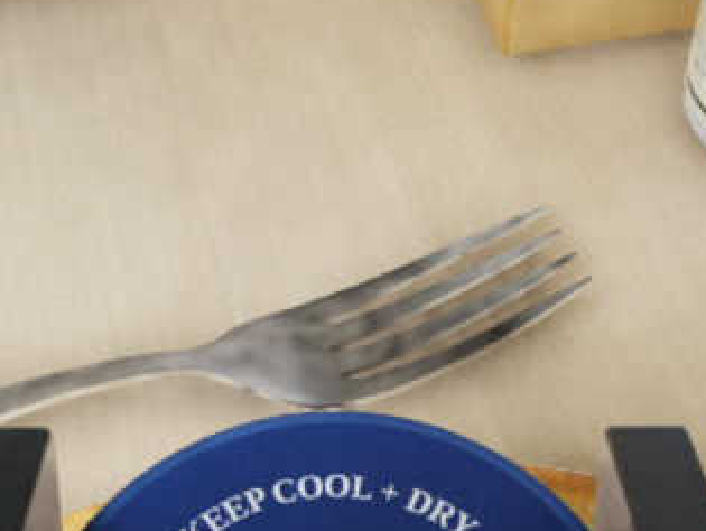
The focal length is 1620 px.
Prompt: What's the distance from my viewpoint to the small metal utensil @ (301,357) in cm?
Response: 29.7

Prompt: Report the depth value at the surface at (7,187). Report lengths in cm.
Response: 33.1

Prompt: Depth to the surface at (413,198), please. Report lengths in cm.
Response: 32.9

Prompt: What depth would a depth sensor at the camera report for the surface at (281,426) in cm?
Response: 14.4

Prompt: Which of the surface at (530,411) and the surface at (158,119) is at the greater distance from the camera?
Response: surface at (158,119)

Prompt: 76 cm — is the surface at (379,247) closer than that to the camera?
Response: Yes

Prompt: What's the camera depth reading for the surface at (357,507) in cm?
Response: 13.8

